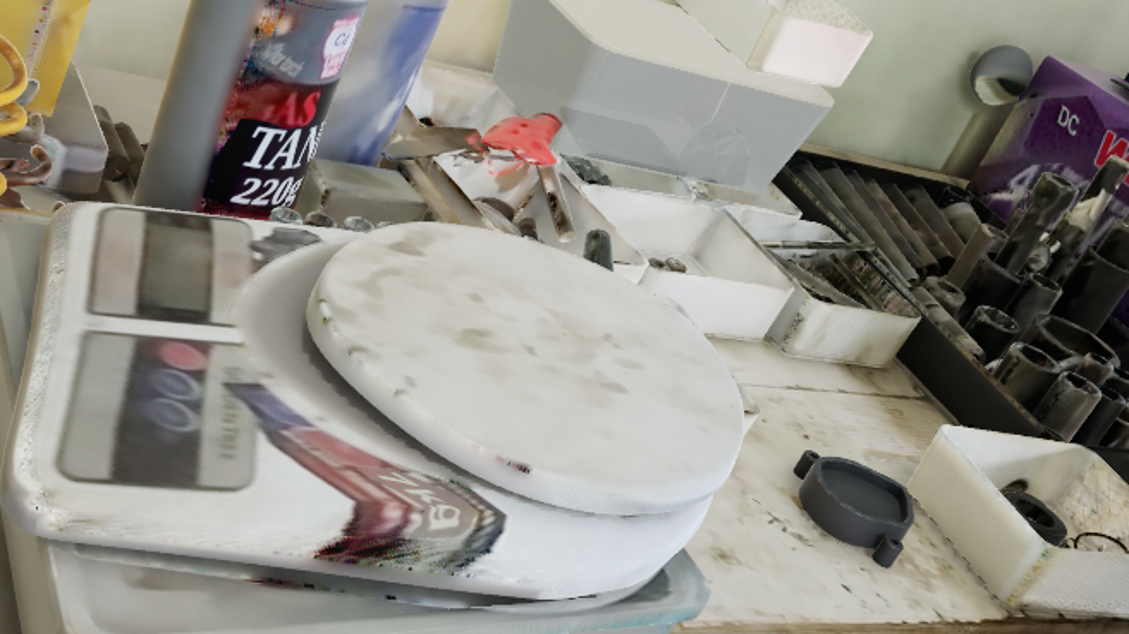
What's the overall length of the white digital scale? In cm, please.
23.3 cm
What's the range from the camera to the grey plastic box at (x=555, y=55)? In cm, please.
82.0 cm
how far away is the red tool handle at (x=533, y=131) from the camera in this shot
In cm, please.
79.7 cm
